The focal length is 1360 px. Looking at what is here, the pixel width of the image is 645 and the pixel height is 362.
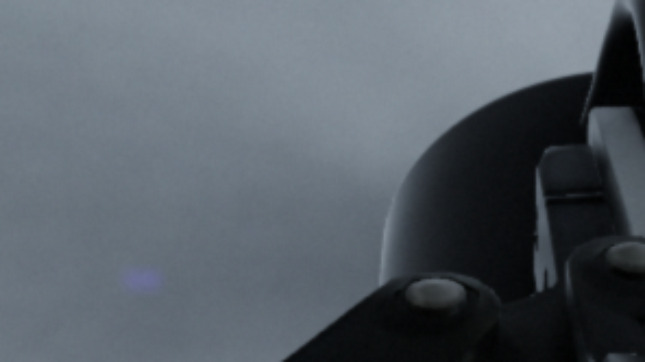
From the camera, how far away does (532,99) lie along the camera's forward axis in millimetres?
223

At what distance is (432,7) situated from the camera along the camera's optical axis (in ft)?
0.949

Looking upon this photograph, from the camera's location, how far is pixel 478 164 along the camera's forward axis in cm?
21.9

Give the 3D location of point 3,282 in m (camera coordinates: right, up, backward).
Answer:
(-0.069, -0.022, -0.300)

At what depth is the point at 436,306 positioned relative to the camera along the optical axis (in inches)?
4.61

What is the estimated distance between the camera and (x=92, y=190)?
29.7cm

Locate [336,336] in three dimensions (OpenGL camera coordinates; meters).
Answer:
(0.001, -0.013, -0.115)

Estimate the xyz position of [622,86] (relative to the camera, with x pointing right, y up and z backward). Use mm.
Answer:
(46, 14, -204)

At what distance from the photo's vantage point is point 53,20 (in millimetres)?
294

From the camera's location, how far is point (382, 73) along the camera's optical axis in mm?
291

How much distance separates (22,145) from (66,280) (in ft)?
0.100

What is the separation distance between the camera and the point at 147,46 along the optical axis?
29.4cm

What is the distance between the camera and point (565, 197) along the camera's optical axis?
149 millimetres
